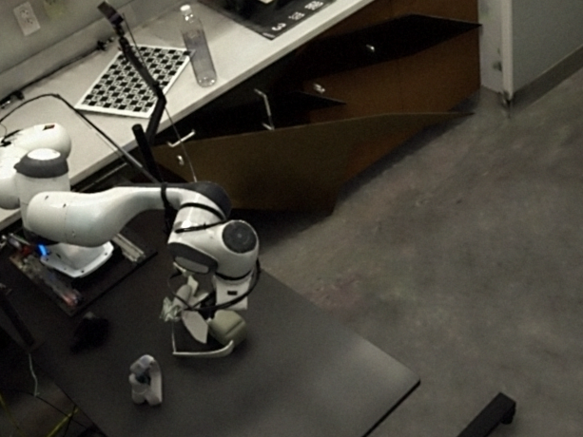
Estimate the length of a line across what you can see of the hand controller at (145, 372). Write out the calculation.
True size ≈ 10.4 cm
Endpoints: (145, 355), (145, 398)
Size in the image = 398 − 355 = 43 px
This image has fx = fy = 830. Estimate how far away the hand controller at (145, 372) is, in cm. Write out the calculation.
Distance from the camera = focal length × true size / size in the image = 830 × 10.4 / 43 = 200.7 cm
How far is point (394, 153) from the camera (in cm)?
367.1
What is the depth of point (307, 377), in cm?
190.3
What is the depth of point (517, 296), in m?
2.96
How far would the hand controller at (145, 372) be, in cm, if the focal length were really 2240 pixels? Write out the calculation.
Distance from the camera = focal length × true size / size in the image = 2240 × 10.4 / 43 = 541.8 cm
